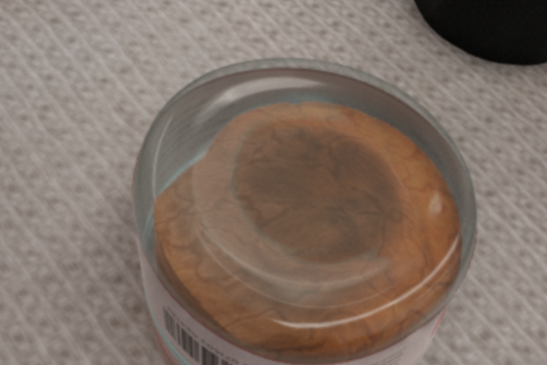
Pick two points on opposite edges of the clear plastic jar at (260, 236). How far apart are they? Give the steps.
Actual size: about 7.7 cm
Edges: (136, 236), (475, 236)
Apparent size = 475 - 136 = 339 px
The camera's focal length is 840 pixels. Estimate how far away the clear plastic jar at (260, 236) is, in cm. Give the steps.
Distance = focal length * actual size / apparent size = 840 * 7.7 / 339 = 19.1 cm
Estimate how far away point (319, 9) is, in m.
0.327
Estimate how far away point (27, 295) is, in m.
0.243
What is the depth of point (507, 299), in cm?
26.5
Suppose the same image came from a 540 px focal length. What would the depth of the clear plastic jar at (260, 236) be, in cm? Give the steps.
Distance = focal length * actual size / apparent size = 540 * 7.7 / 339 = 12.3 cm
